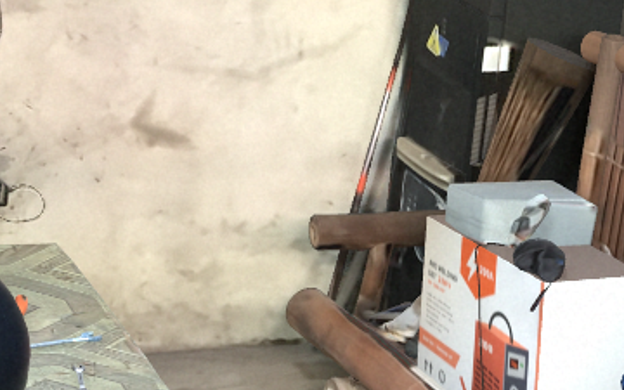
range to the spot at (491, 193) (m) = 4.76
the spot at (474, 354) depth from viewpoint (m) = 4.78
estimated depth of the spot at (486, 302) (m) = 4.72
